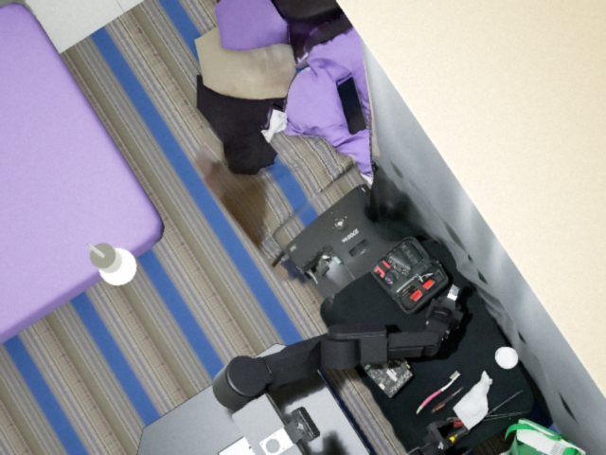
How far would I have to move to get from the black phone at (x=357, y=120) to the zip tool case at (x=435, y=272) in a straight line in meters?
0.62
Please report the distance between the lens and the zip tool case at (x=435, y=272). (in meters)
4.48
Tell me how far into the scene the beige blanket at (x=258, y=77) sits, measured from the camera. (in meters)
4.86
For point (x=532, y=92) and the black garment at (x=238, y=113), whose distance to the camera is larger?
black garment at (x=238, y=113)
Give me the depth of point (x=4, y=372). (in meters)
4.83
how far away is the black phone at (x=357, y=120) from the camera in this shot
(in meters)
4.80
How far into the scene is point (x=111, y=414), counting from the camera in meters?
4.78
